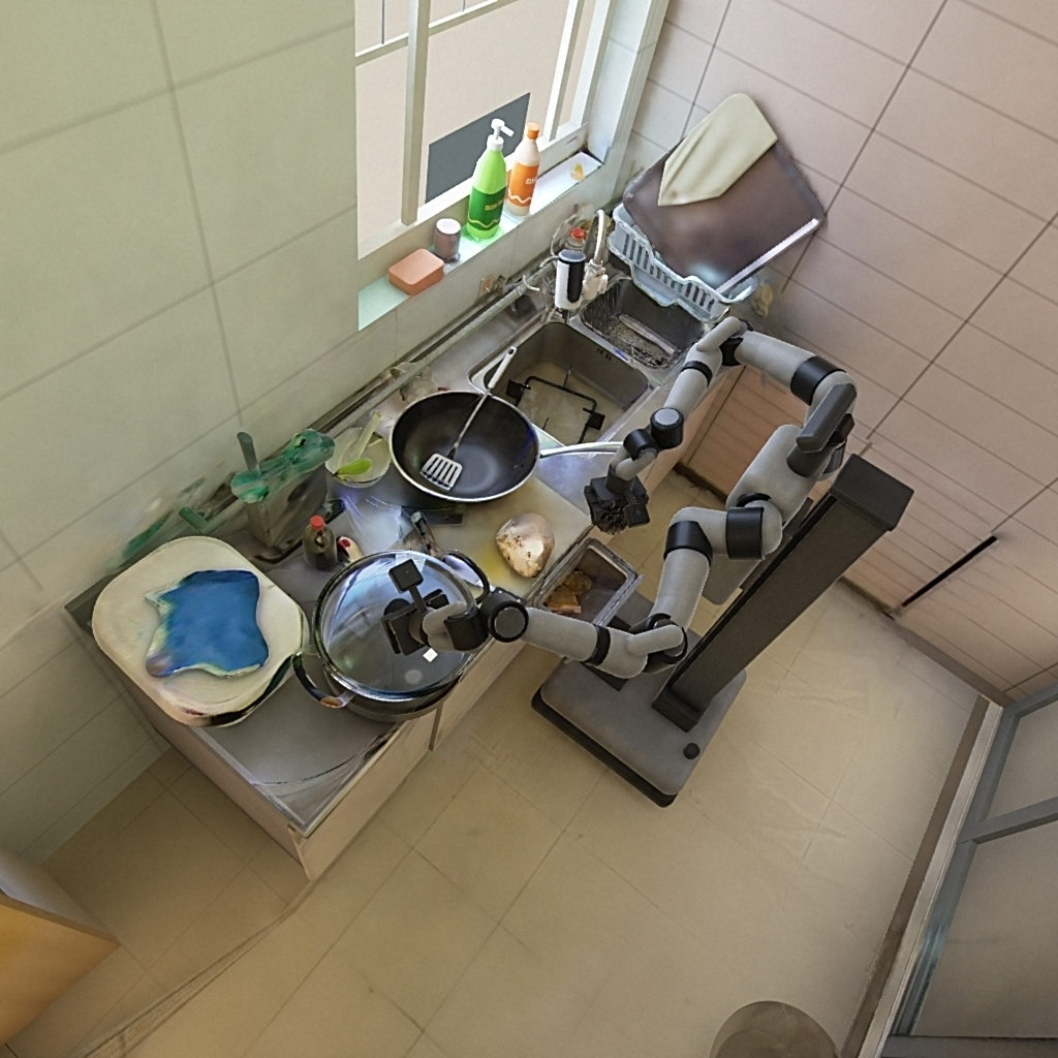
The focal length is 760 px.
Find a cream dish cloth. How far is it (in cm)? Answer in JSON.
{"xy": [742, 136], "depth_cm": 188.6}
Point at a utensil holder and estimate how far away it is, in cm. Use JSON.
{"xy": [279, 508], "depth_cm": 147.8}
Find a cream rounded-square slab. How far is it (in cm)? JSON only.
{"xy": [121, 607], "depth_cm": 128.4}
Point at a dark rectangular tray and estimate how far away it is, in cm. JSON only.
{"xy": [773, 182], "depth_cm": 193.5}
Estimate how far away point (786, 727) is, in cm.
242.1
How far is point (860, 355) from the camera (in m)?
2.113
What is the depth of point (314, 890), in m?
1.941
